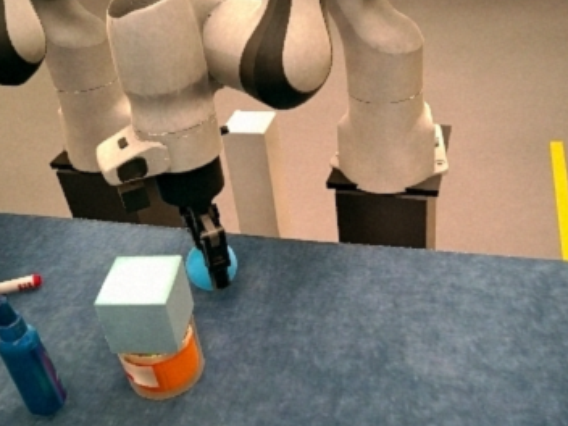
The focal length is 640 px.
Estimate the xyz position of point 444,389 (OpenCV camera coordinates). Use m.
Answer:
(0.165, 0.182, 0.652)

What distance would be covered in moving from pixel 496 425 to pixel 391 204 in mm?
410

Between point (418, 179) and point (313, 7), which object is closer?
point (313, 7)

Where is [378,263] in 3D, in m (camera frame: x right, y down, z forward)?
(0.123, 0.066, 0.825)

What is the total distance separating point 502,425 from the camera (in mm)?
610

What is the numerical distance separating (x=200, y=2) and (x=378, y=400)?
1.436ft

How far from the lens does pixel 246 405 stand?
667 millimetres

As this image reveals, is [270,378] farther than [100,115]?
No

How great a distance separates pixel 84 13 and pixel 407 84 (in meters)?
0.532

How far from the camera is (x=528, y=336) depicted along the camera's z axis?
2.280ft

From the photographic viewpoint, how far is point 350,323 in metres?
0.744

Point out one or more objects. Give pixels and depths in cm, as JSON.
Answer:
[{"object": "blue spray bottle", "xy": [45, 378], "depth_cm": 66.4}, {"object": "pale cube", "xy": [123, 304], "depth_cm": 61.6}, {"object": "clear round container", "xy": [149, 380], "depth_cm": 66.9}]

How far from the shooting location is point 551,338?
689 millimetres

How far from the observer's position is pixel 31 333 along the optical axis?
0.644 metres

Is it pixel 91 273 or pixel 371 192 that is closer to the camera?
pixel 91 273

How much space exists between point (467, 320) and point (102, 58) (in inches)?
27.02

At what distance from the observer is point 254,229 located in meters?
1.228

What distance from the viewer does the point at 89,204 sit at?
3.775 ft
